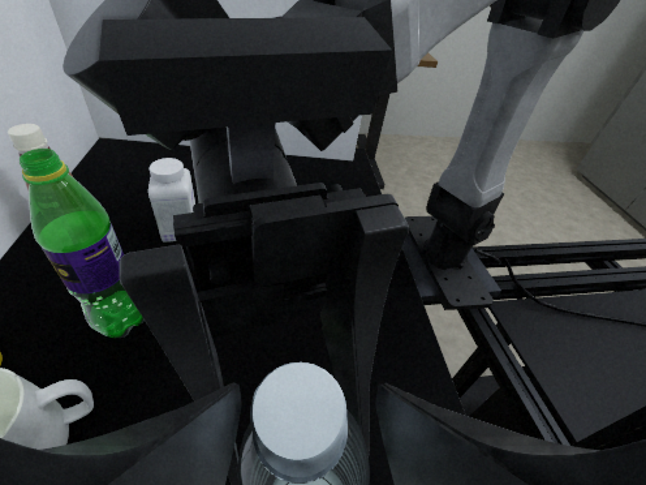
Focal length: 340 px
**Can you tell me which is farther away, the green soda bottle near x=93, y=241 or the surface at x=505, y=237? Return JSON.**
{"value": "surface at x=505, y=237"}

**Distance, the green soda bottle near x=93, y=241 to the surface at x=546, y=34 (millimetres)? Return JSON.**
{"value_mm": 442}

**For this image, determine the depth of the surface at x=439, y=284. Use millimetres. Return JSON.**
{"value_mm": 525}

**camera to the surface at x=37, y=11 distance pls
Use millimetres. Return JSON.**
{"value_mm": 527}

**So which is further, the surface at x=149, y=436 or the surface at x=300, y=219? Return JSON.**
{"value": "surface at x=300, y=219"}

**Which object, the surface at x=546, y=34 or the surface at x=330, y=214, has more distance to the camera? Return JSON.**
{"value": "surface at x=546, y=34"}

